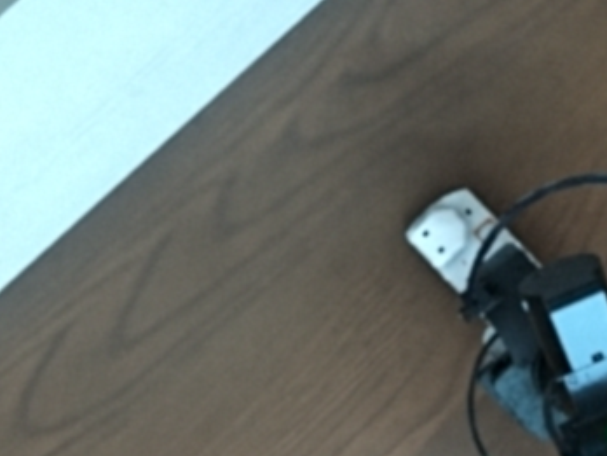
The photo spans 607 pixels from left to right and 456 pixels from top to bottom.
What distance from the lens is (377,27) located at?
109.4 cm

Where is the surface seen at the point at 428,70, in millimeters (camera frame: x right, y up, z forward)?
(110, 138, 1082)

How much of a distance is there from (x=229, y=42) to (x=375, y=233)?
0.203 meters

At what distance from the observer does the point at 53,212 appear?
105.7 centimetres

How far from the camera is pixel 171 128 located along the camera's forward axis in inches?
43.18

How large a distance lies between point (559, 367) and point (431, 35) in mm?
401

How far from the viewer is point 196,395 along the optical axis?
107.5 cm

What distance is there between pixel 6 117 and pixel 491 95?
16.55 inches

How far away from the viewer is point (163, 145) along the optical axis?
1.109m

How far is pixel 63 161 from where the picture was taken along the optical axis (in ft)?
3.245

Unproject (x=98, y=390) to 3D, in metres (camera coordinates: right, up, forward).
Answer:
(-0.176, -0.141, 1.088)

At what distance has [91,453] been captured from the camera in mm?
1081

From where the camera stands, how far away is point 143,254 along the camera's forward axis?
109.8cm

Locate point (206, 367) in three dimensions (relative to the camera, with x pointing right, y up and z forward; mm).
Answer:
(-83, -121, 1076)

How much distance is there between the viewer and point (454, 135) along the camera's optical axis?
107.1cm
